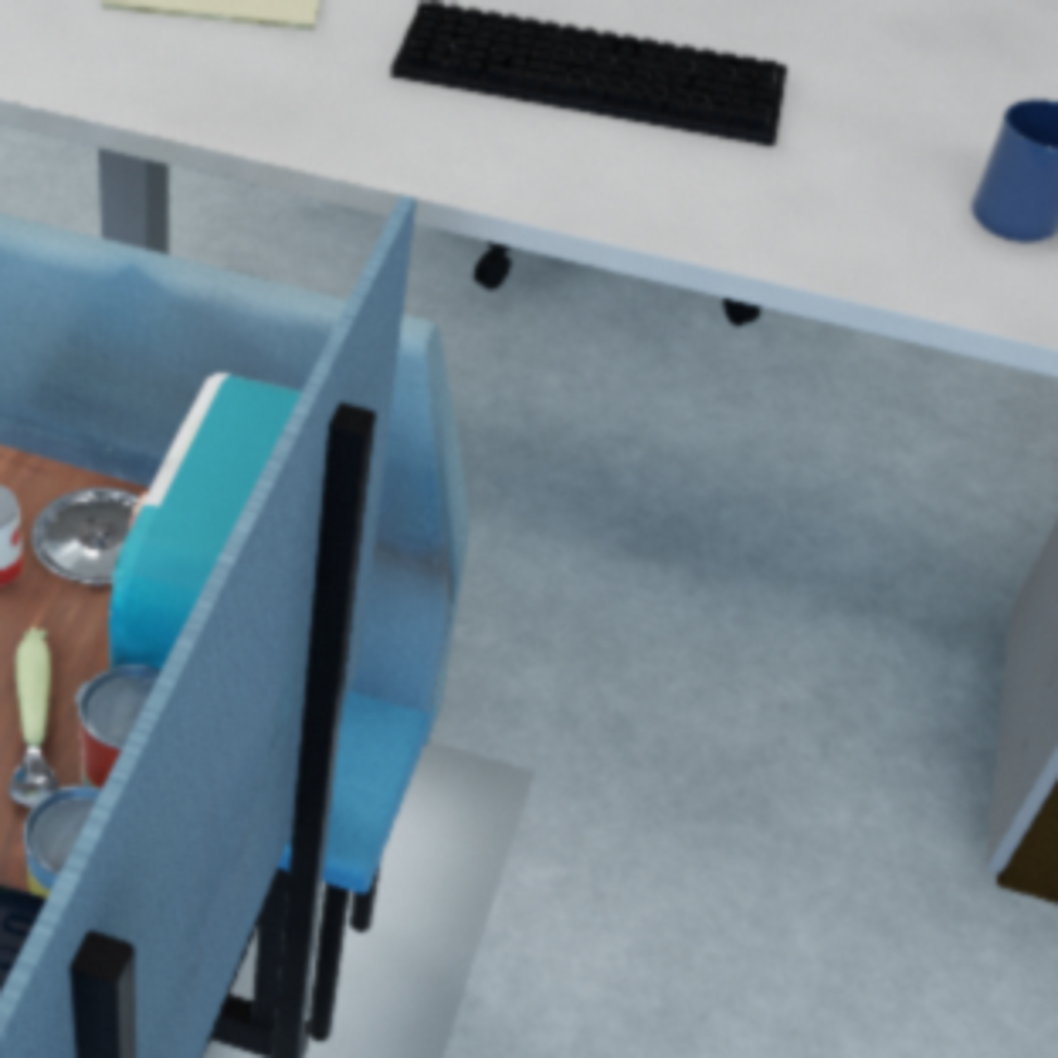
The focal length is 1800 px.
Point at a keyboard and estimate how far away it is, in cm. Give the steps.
Position in the image: (473, 49)
Endpoints: (403, 36), (779, 105)
Size in the image = √((779 - 403)² + (105 - 36)²) = 382 px
Actual size ≈ 35.4 cm
Depth = focal length × actual size / size in the image = 1800 × 35.4 / 382 = 166.8 cm
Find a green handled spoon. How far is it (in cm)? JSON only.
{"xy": [32, 679], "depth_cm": 120.0}
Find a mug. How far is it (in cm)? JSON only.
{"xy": [1025, 181], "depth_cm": 151.6}
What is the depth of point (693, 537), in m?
2.329
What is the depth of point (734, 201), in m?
1.585
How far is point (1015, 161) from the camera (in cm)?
151.3
